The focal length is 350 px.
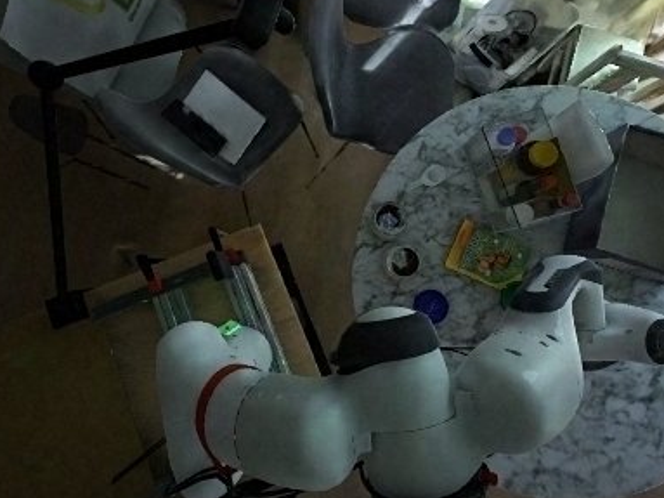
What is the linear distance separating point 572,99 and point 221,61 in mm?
1113

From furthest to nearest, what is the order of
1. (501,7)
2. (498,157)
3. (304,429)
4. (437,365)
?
(501,7) > (498,157) > (437,365) > (304,429)

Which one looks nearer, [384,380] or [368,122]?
[384,380]

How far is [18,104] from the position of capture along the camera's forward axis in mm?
956

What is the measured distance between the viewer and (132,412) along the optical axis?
2.943 feet

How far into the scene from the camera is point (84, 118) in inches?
47.58

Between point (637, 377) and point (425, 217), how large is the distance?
2.101ft

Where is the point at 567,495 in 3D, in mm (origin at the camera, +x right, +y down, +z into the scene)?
(557, 585, 895)

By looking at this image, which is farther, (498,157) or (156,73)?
(156,73)

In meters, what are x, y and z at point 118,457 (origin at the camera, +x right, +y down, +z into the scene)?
(-0.548, 0.530, 0.888)

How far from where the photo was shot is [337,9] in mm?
1035

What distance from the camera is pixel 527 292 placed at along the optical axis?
488mm

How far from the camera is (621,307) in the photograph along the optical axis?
1.978 feet

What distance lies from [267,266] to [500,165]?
0.626 meters

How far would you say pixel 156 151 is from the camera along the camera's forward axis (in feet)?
2.837

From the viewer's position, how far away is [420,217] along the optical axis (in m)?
0.922

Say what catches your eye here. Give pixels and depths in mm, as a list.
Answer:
- counting book (484, 254): 912 mm
- black flat rectangle (195, 124): 1176 mm

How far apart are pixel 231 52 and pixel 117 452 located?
1.291m
